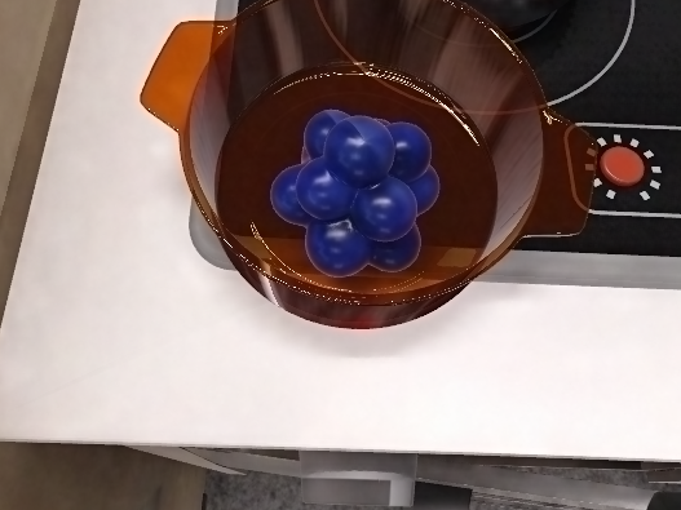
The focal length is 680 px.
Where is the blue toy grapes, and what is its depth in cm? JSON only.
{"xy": [331, 189], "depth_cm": 16.0}
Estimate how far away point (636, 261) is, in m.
0.182
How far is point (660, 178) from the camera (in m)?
0.193
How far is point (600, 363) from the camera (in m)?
0.174
